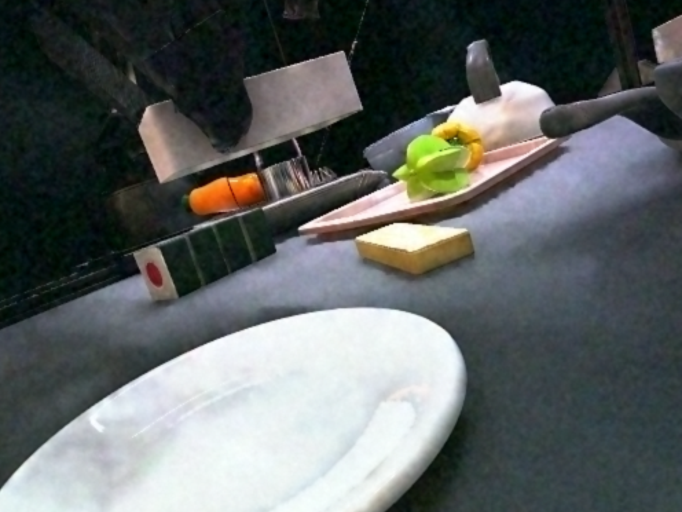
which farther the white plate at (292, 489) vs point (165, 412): point (165, 412)
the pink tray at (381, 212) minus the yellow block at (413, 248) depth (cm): 12.5
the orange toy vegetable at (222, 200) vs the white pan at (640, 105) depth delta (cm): 36.2
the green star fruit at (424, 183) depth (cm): 34.2
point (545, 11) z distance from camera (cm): 67.2
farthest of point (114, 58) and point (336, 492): point (114, 58)
